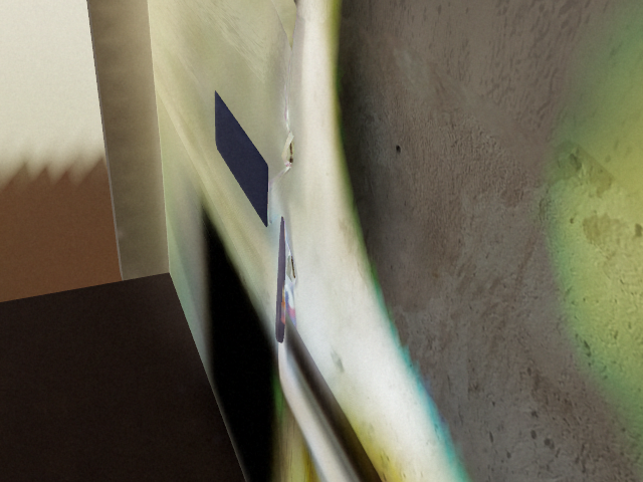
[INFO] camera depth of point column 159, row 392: 1.95 meters
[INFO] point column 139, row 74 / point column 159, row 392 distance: 0.97 meters
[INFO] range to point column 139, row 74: 1.98 meters
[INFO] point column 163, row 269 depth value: 2.41 meters
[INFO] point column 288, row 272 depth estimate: 1.04 meters
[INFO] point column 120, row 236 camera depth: 2.27 meters
